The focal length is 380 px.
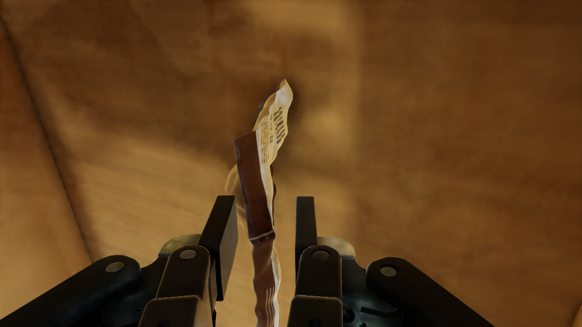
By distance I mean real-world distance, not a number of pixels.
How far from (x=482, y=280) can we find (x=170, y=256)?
6.19 inches

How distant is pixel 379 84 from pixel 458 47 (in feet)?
0.116

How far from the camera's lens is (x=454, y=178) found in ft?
0.570

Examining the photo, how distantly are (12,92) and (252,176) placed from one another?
0.891 feet

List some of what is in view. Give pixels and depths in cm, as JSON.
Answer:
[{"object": "snack packet", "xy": [242, 177], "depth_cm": 12.8}]

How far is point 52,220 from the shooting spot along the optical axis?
1.137ft

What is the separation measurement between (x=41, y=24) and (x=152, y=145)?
114 mm

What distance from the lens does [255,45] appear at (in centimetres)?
19.2

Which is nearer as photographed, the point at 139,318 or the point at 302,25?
the point at 139,318

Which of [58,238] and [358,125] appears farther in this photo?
[58,238]

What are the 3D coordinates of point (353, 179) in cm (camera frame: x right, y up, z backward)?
(3.3, -0.8, -19.9)

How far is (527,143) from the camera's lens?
15.3cm

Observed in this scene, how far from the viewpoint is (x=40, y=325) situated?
0.084 meters

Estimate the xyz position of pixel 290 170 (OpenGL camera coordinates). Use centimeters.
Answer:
(0.0, -0.4, -21.6)

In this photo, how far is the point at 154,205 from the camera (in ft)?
0.969

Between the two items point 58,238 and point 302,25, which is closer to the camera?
point 302,25

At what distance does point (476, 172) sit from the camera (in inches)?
6.61

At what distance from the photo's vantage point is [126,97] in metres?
0.256
